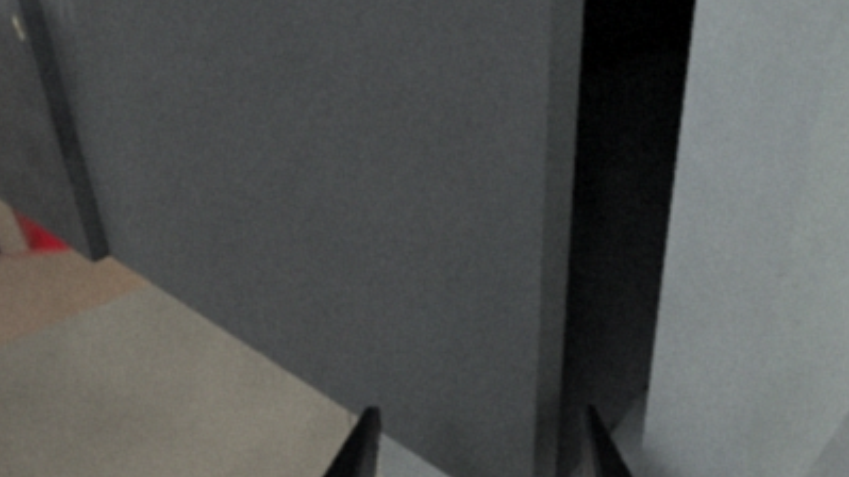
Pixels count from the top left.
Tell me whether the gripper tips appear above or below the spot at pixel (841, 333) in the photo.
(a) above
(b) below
(b)
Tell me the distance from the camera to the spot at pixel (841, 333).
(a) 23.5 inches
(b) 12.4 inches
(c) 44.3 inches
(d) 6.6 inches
(d)
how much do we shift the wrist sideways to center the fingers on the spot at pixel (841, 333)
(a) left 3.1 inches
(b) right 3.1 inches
(b)
